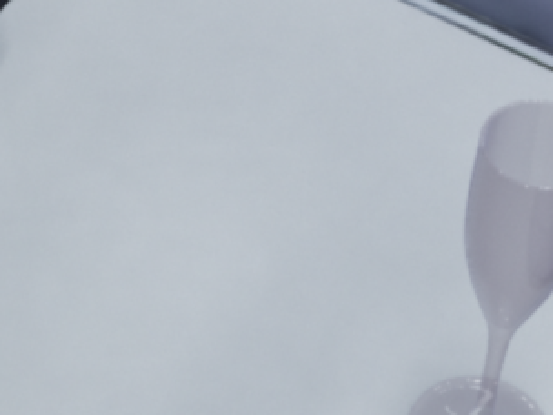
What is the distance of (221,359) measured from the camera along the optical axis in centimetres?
173.8

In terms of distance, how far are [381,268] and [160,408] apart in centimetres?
14.5

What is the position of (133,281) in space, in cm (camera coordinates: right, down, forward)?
(-7.1, 3.7, 176.6)

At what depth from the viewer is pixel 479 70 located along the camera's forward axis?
188.3 centimetres

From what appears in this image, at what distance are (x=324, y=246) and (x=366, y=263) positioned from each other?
23mm

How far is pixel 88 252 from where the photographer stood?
1776mm

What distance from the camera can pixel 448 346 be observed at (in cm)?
175.6

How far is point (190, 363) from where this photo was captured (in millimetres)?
1735

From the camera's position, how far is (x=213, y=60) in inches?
73.63

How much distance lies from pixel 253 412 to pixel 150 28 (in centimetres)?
26.0

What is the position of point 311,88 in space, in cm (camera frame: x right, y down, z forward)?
(1.9, -6.3, 186.3)

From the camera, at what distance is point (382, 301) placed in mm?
1771

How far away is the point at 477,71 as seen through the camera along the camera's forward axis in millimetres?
1882

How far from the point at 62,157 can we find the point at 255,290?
5.04 inches
